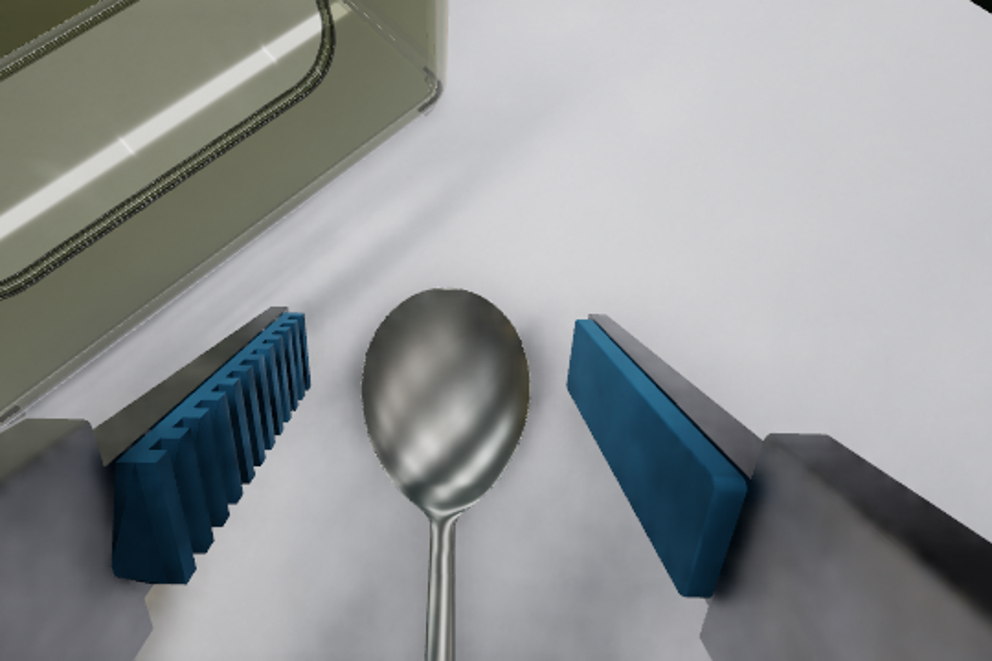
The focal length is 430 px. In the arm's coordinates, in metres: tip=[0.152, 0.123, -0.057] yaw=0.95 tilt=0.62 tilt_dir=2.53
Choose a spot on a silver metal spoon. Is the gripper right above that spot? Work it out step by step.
Silver metal spoon: at (430, 388)
Spot straight below the gripper: (439, 361)
Offset right in the picture ≈ -0.002 m
Offset up in the picture ≈ -0.006 m
Picture right, in the arm's axes = (cos(yaw), sin(yaw)) = (cos(0.95), sin(0.95)) = (0.582, 0.813)
Picture up, in the arm's axes = (-sin(yaw), cos(yaw)) = (-0.813, 0.582)
Move = offset right * picture right + offset up * picture up = -0.002 * (0.582, 0.813) + (-0.006) * (-0.813, 0.582) = (0.004, -0.005) m
New position = tip + move = (0.152, 0.123) + (0.004, -0.005) = (0.156, 0.118) m
Distance to move = sqrt(0.004^2 + (-0.005)^2) = 0.006 m
Lined up (within 0.02 m)? 0.006 < 0.02, so yes
